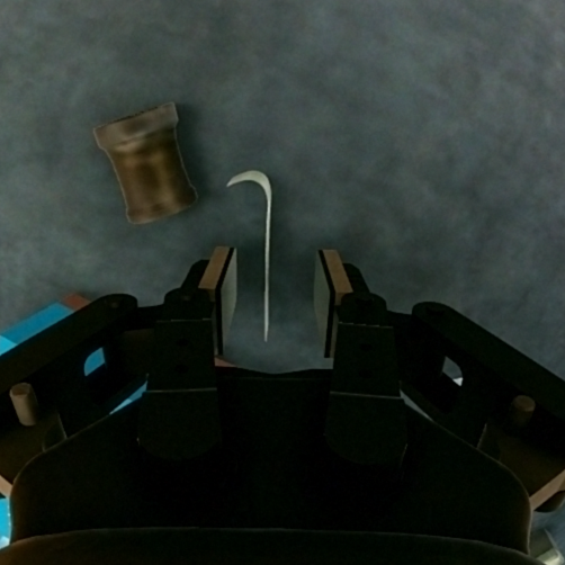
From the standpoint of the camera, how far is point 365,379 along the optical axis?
0.075m

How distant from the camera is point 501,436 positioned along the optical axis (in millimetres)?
76

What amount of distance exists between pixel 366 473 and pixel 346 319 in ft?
0.175

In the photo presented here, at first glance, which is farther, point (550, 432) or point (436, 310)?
point (436, 310)

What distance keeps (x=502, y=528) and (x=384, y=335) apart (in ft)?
0.152

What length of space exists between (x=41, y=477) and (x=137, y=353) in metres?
0.054

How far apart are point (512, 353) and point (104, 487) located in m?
0.086

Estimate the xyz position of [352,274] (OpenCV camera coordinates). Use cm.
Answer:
(2.3, -0.3, 14.2)

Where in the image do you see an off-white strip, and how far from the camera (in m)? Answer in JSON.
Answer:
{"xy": [258, 177], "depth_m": 0.147}

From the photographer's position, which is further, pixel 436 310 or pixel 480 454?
pixel 436 310

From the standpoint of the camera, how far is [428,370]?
0.358 feet

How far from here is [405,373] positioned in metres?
0.111

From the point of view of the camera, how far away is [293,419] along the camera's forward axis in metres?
0.074

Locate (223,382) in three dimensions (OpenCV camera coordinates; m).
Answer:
(-0.011, 0.019, 0.083)

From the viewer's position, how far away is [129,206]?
0.138 metres

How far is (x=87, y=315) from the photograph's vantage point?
0.100 metres

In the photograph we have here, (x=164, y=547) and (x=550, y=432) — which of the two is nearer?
(x=164, y=547)

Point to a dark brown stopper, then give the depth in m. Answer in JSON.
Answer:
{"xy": [145, 172], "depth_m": 0.130}

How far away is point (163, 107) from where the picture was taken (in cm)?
12.5
